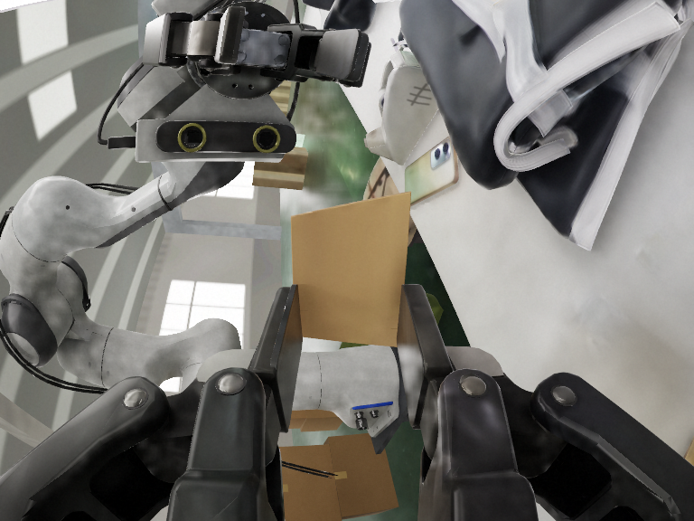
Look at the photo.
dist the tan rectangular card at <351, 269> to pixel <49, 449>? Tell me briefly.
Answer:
Around 8.4 cm.
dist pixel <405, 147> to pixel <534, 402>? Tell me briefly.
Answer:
Around 59.5 cm.
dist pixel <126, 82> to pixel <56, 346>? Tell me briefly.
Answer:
Around 39.6 cm.
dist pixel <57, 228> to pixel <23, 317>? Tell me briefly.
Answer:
Around 14.9 cm.
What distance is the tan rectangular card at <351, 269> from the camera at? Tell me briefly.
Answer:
Looks like 9.2 cm.
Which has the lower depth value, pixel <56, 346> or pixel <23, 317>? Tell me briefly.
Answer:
pixel <23, 317>
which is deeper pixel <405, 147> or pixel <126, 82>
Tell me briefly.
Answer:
pixel <405, 147>
